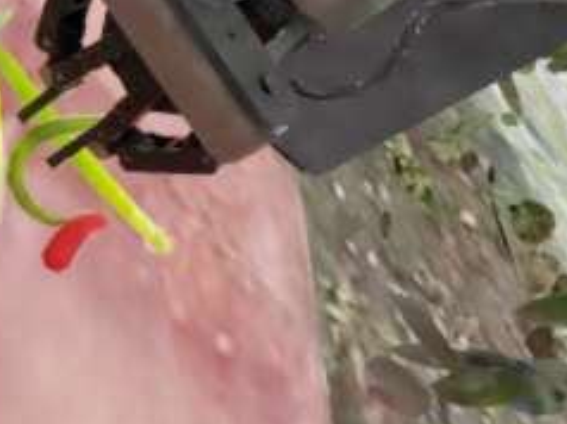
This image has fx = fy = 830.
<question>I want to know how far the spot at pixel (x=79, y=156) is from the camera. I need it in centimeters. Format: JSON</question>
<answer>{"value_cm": 49.1}</answer>
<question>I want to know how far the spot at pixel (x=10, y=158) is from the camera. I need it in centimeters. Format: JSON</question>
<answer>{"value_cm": 44.8}</answer>
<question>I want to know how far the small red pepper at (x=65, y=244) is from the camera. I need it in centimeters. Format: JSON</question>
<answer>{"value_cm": 44.3}</answer>
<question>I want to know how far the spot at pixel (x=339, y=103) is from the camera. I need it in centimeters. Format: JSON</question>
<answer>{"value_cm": 68.9}</answer>
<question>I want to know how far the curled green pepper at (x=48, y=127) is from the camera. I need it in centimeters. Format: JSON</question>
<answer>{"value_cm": 46.8}</answer>
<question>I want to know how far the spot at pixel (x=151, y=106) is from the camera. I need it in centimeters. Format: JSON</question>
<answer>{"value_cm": 41.3}</answer>
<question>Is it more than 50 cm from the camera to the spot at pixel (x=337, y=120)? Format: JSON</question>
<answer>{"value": true}</answer>
